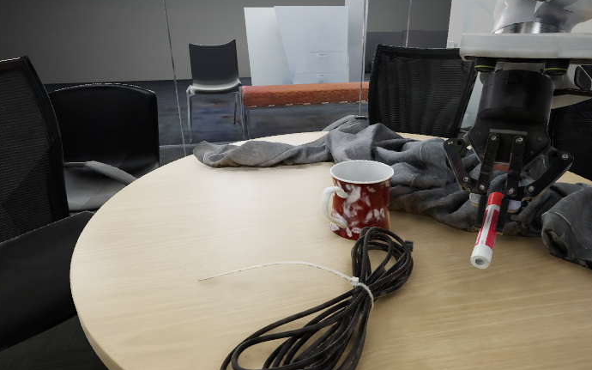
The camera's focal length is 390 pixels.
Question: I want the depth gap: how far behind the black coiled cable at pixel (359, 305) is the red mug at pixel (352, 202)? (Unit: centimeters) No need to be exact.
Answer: 16

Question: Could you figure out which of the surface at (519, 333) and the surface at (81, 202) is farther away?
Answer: surface at (81, 202)

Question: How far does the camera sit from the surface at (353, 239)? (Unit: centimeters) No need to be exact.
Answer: 56

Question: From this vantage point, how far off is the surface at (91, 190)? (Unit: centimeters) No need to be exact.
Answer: 161

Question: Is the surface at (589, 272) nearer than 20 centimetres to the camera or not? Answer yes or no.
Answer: No

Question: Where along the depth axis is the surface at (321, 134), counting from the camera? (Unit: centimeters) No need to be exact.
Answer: 110

